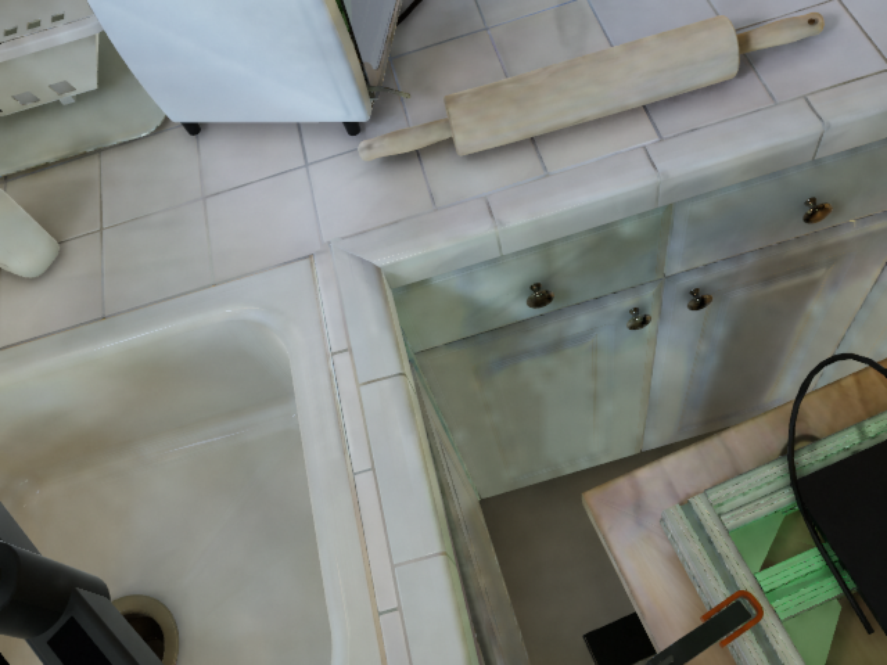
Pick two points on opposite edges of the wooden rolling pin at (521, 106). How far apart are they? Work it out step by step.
Actual span ≈ 45.0 cm
Opposite edges: (359, 154), (823, 18)
Span in the image = √((823 - 359)² + (154 - 18)²) = 484 px
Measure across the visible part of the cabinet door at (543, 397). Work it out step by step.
Actual span ≈ 30.0 cm
Opposite edges: (447, 426), (651, 365)
Span in the image = √((651 - 447)² + (426 - 365)²) = 213 px
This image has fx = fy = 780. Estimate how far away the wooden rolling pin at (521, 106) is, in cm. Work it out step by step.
Depth = focal length · actual span / span in the image = 780 · 45.0 / 484 = 72.5 cm
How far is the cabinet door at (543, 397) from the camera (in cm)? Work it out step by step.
Depth = focal length · actual span / span in the image = 780 · 30.0 / 213 = 109.9 cm
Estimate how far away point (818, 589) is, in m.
0.59
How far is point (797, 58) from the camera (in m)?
0.76
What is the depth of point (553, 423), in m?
1.20
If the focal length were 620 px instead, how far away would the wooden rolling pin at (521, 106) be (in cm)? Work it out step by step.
Depth = focal length · actual span / span in the image = 620 · 45.0 / 484 = 57.6 cm
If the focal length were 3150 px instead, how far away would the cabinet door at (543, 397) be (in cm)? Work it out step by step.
Depth = focal length · actual span / span in the image = 3150 · 30.0 / 213 = 443.7 cm
